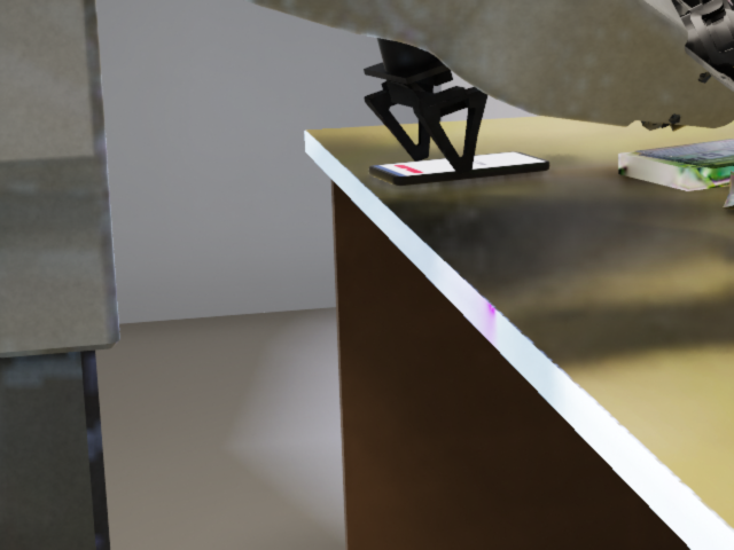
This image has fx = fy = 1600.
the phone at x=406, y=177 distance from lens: 1.46 m
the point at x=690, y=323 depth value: 0.97 m
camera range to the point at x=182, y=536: 2.59 m
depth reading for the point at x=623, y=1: 0.85 m
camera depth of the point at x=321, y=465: 2.89 m
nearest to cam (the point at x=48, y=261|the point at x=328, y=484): the point at x=48, y=261
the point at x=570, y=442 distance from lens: 1.93 m
